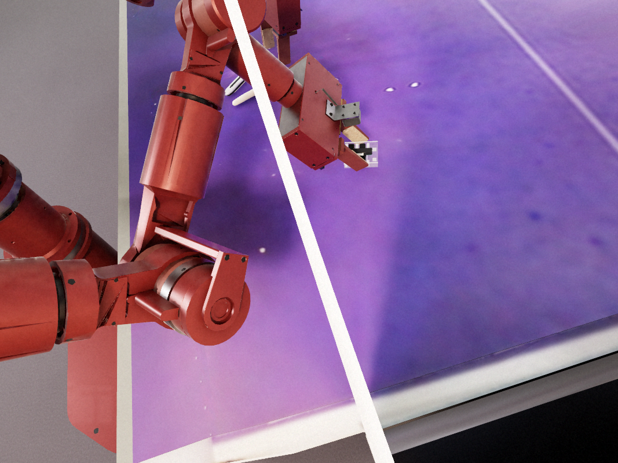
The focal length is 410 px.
From the camera's point of view, how much farther is point (26, 380) than point (302, 413)? Answer in cm. Round it. Say it as you would aloud.
Answer: eighty-nine centimetres
How much further from the camera does point (591, 436) appear to be than point (201, 87)? Answer in cm. Round it. Say it as you would aloud.
Answer: sixty-five centimetres
how far between point (269, 31) and point (302, 413)
Answer in cm. Round it. Say it as you would aloud.
Answer: sixty-nine centimetres
Depth reading at point (269, 31)? Answer in cm. Round it. Say it as you would aloud.
Answer: eighty centimetres
